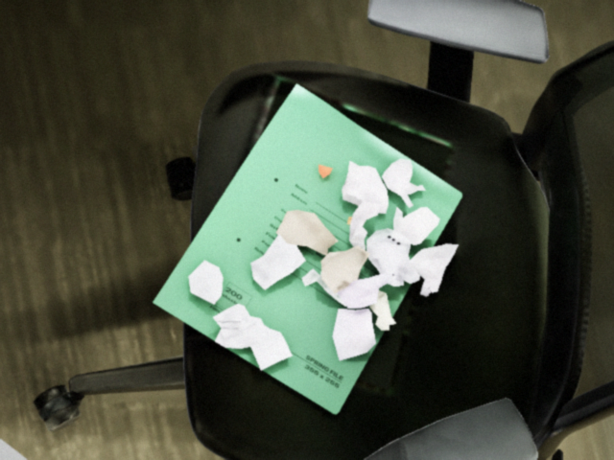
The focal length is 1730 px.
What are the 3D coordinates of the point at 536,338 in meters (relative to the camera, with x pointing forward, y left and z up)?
(2.167, -0.288, -0.137)

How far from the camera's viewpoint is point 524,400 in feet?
6.99

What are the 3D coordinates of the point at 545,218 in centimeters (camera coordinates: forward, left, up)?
(223.4, -30.8, 1.4)

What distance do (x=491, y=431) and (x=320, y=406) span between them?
0.23m

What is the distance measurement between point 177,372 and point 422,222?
0.49m

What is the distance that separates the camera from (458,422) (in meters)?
1.94

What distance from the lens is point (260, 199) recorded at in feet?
7.00

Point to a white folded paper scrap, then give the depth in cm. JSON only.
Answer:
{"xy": [279, 346], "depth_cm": 205.9}

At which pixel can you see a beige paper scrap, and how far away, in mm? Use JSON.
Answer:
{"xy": [336, 276], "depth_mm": 2096}

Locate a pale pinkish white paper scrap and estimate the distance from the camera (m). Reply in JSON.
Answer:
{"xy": [345, 333], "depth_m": 2.089}

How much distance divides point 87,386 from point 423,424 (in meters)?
0.57

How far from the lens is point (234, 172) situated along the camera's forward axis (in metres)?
2.16

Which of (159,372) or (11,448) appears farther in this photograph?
(159,372)

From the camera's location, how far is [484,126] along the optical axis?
2256mm

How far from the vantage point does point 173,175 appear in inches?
103.03

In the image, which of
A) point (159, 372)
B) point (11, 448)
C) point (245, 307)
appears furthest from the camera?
point (159, 372)

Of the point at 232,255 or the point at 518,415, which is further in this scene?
the point at 232,255

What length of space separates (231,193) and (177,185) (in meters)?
0.50

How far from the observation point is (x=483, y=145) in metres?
2.25

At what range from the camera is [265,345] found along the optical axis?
80.93 inches
